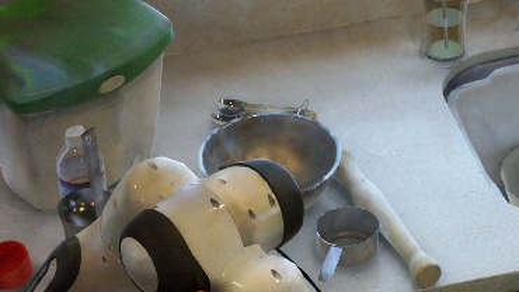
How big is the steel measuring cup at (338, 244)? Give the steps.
Real size ≈ 8.2 cm
Edge pixels: (317, 244), (378, 244)
Apparent size = 378 - 317 = 61 px
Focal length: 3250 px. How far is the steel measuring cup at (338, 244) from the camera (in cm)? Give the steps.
Depth = focal length × real size / apparent size = 3250 × 8.2 / 61 = 436.9 cm
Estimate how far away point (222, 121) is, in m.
4.58
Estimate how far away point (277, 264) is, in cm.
355.0
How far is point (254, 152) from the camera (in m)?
4.51
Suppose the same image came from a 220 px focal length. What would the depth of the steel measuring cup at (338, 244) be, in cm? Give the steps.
Depth = focal length × real size / apparent size = 220 × 8.2 / 61 = 29.6 cm
